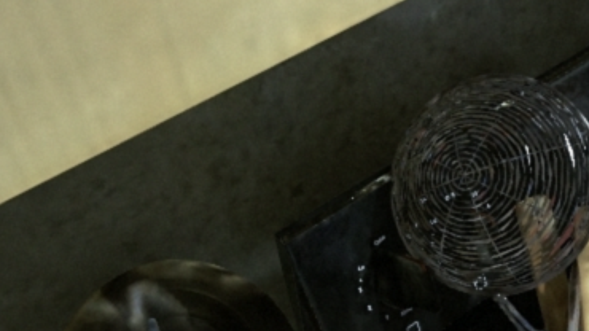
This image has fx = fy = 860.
Input: Work out how far the wire strainer near x=441, y=276 is from point x=109, y=266.
[A] 24.7 cm
[B] 12.9 cm
Output: [A] 24.7 cm
Input: Estimate how far from the lens point x=109, y=266 is.
[A] 64.6 cm
[B] 36.2 cm
[C] 20.3 cm
Output: [A] 64.6 cm
Input: Tell me: the wire strainer near x=441, y=276 or point x=351, y=126, which is nearer the camera?
[A] the wire strainer near x=441, y=276
[B] point x=351, y=126
Output: [A] the wire strainer near x=441, y=276
Input: Distance of point x=249, y=271 relative to point x=120, y=271?
[A] 7.1 cm
[B] 34.0 cm
[C] 12.0 cm
[D] 20.2 cm
Output: [C] 12.0 cm
Input: What distance is point x=249, y=271 from the camera at?
[A] 640.1 cm
[B] 150.3 cm
[C] 310.2 cm
[D] 72.8 cm
Output: [D] 72.8 cm
Input: Please report the distance between the lens and point x=104, y=132.
[A] 17.2 cm
[B] 70.8 cm
[C] 27.6 cm
[D] 44.2 cm
Output: [C] 27.6 cm
